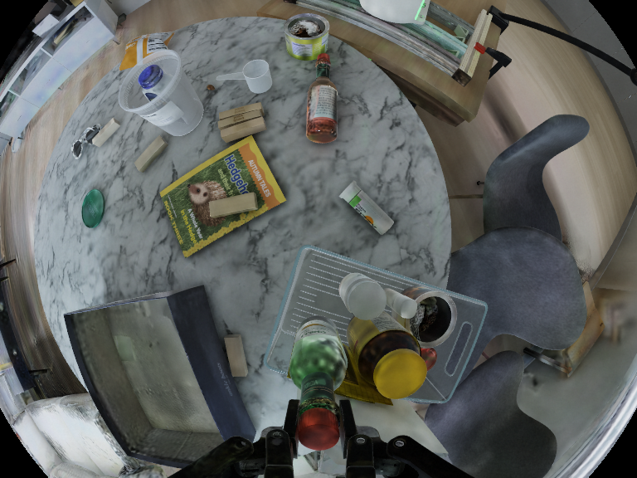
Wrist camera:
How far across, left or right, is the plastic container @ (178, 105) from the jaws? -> left: 0.217 m
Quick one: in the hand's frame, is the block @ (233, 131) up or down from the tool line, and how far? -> up: 0.292 m
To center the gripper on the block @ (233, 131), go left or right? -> left
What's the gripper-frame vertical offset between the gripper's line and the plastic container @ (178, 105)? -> up: 0.322 m
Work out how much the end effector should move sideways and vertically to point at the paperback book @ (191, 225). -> left: 0.211 m, up: 0.140 m
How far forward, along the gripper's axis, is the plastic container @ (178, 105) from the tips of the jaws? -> 0.161 m
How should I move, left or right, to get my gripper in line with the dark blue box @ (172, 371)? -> left
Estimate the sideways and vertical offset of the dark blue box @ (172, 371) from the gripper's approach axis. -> left: 0.278 m, down: 0.133 m
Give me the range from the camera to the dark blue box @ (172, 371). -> 0.368 m
